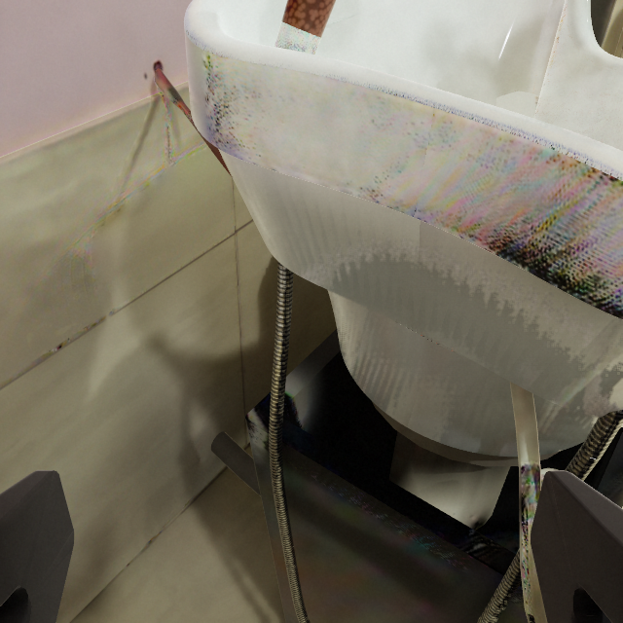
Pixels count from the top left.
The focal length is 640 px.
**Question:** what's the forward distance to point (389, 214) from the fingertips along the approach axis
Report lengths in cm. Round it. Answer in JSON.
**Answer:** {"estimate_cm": 26}

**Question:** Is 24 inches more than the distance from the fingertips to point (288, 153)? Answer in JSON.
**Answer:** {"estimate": true}

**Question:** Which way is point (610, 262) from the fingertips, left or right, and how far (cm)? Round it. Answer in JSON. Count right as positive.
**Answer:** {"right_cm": 12}

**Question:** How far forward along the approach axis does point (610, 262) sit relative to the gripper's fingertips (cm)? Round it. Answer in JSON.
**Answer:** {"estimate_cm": 17}

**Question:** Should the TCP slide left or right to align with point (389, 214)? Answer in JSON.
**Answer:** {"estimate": "right"}

